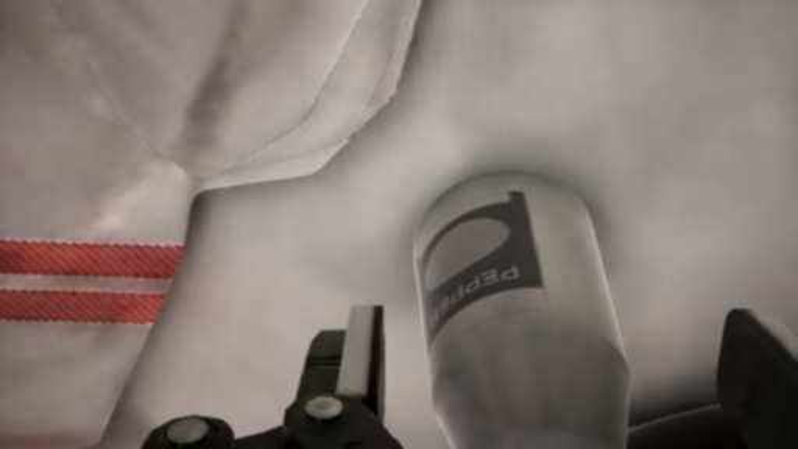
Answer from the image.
1. What's the spacing between the jaw tips and the surface at (251, 144) in inches?
2.9 inches
2. Looking at the wrist camera feed, what's the up/down separation between the surface at (391, 7) and the gripper's pointing line in inches?
up: 2.6 inches
3. What's the approach-axis offset to the surface at (391, 7) from the fingertips in inches?
0.4 inches
4. Along the gripper's pointing direction, would the surface at (323, 245) lie beyond a 2.5 inches advance?
no
5. Move the jaws to point at the surface at (323, 245): how far each way in inches?
left: 1.9 inches, up: 0.3 inches
